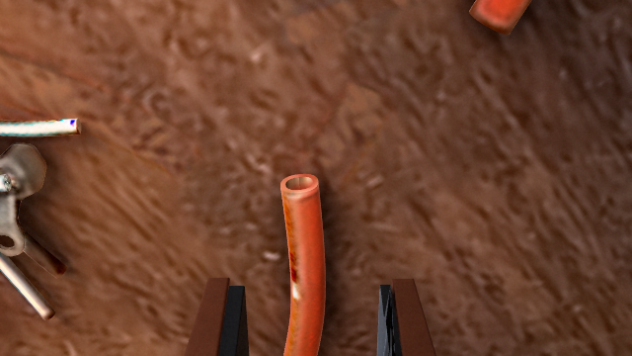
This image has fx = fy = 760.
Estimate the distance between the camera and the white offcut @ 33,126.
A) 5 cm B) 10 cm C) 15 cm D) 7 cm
C
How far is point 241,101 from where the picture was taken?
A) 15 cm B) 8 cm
A
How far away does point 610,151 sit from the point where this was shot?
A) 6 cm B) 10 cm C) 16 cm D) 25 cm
C
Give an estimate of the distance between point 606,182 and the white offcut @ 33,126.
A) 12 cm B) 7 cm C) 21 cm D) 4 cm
A
